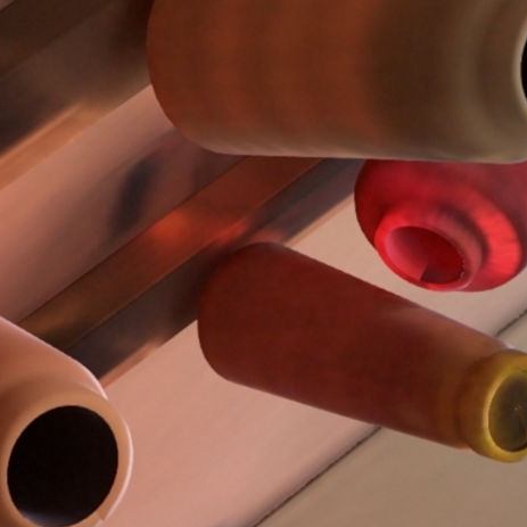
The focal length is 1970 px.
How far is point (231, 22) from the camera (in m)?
0.375
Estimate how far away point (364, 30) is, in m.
0.345
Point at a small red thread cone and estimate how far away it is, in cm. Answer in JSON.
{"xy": [290, 343], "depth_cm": 48.9}
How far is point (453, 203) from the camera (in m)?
0.458
